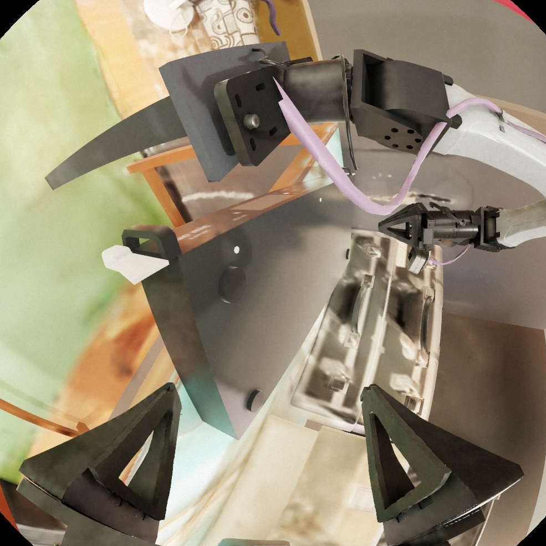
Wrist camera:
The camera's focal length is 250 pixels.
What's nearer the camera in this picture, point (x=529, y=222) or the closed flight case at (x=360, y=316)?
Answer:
point (x=529, y=222)
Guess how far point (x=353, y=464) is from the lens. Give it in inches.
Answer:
approximately 9.0 inches
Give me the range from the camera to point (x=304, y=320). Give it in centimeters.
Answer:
approximately 29.2 centimeters
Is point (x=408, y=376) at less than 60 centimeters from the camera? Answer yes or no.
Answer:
yes
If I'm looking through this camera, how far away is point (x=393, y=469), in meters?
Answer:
approximately 0.075 meters
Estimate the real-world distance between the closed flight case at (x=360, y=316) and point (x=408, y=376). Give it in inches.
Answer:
approximately 6.9 inches
